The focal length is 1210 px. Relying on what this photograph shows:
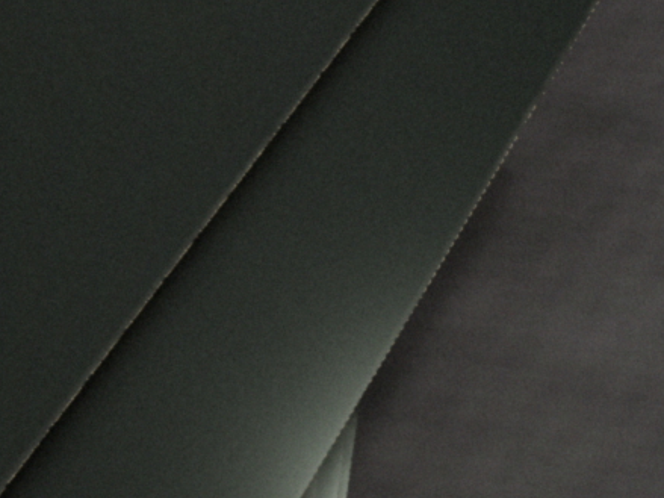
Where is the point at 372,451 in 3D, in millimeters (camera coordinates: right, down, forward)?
(9, 45, 273)

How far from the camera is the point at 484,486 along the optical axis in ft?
0.890

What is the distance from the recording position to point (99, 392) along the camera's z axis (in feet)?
0.542

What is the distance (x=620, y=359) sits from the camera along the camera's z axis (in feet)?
0.951

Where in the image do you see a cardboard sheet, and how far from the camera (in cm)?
(342, 495), 16.7 cm

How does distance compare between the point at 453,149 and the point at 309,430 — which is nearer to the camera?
the point at 309,430

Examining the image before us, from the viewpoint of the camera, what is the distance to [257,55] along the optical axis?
0.633ft

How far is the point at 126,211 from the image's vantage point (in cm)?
17.7

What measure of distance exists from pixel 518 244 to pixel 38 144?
15.2cm

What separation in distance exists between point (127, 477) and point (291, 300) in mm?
35

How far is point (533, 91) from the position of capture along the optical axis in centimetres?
19.7

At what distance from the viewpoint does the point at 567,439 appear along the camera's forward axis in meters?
0.279

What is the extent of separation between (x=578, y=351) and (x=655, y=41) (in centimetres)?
9.9

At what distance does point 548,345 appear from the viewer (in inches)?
11.42

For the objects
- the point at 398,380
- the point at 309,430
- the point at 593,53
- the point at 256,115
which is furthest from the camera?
the point at 593,53

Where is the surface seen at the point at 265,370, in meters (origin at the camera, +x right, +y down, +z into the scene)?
(-0.009, 0.017, 0.169)

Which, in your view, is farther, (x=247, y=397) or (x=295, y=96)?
(x=295, y=96)

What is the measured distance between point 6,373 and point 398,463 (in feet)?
0.421
